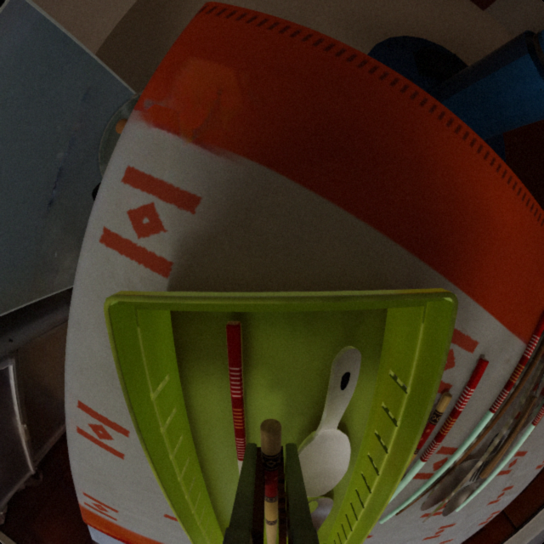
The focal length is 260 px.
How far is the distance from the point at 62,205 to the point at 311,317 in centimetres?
63.0

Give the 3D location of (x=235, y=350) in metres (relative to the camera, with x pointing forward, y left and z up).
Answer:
(0.112, 0.016, -0.035)

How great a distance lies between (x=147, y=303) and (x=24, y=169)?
50.8 centimetres

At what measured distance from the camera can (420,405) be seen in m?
0.086

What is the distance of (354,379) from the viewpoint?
9.3 centimetres

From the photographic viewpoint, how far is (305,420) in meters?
0.128

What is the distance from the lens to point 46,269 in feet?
1.583

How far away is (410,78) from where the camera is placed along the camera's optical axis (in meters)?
0.508

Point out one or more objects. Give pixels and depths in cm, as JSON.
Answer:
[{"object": "white spoon", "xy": [334, 449], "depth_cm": 13.1}, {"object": "large steel spoon", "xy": [436, 494], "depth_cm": 14.6}]

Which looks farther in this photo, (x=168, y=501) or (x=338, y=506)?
(x=338, y=506)

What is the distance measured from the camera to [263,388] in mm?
124

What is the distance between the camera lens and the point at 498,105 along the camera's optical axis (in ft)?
0.965

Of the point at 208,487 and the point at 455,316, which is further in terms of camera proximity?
the point at 208,487

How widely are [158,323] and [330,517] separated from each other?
0.216 meters

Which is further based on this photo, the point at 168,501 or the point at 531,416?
the point at 531,416

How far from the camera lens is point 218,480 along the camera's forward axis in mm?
139

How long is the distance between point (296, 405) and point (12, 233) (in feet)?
1.891

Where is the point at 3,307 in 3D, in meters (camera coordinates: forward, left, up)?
(0.357, 0.580, -0.076)
